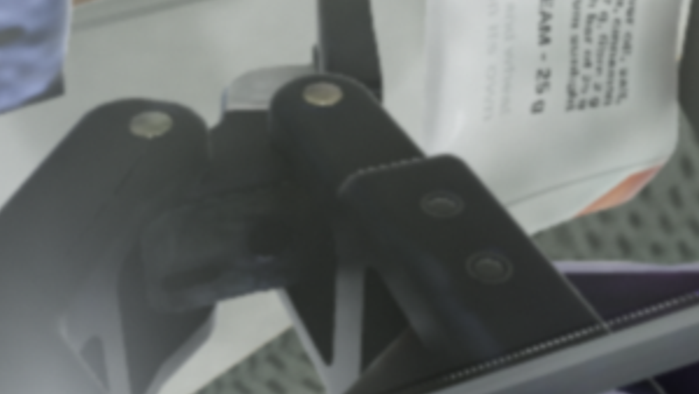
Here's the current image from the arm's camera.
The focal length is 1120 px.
- Please give distance of the surface at [544, 381] from the surface at [641, 390].
- 3.0 cm
- Let me know the depth of the surface at [562, 369].
- 5.2 cm
- Check: the surface at [648, 369] nearer than 6.8 cm to camera? Reply YES or NO.
- YES
- The surface at [544, 381] — depth?
- 5.2 cm
- Say the depth of the surface at [662, 341].
- 5.3 cm
- Quick check: how far is the surface at [662, 341] from the surface at [497, 392]?
- 0.8 cm
- What's the z-distance of the surface at [497, 392] from the camera?
- 5.1 cm
